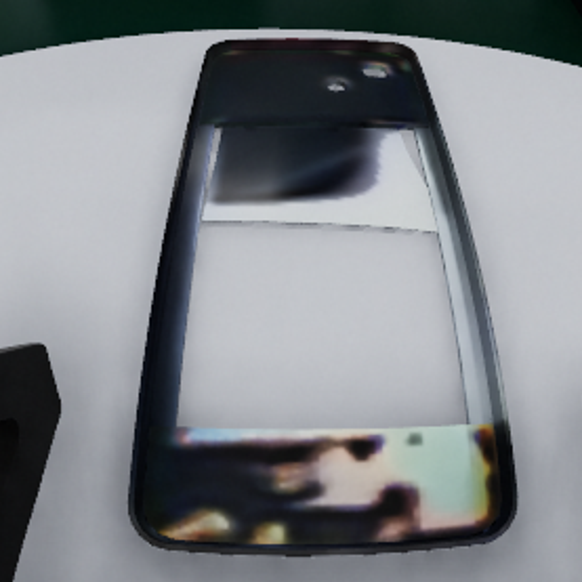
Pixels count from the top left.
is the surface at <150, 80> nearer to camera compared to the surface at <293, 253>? No.
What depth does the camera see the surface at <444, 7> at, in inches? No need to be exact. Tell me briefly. Looks like 8 in.
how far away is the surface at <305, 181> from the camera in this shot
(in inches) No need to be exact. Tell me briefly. 5 in or so.
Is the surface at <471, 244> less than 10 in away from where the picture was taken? Yes.
